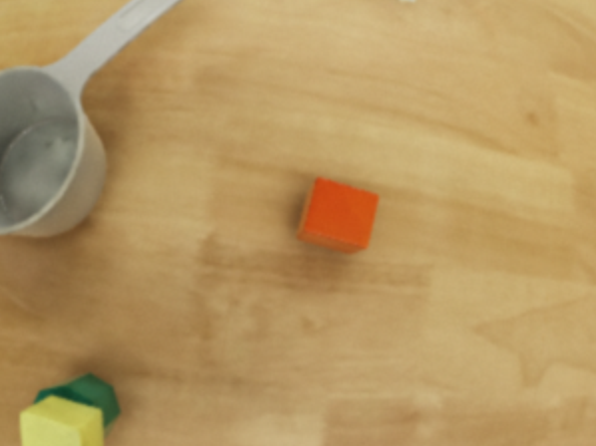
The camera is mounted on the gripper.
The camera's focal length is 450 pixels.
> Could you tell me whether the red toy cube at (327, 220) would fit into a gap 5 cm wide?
yes
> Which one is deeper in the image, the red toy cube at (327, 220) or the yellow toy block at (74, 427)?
The red toy cube is the more distant one.
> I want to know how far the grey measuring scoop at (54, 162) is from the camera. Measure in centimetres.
Approximately 25 cm.
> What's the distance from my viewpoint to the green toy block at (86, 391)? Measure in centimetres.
Its depth is about 21 cm.
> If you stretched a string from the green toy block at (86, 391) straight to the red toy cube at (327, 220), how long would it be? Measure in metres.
Roughly 0.15 m.
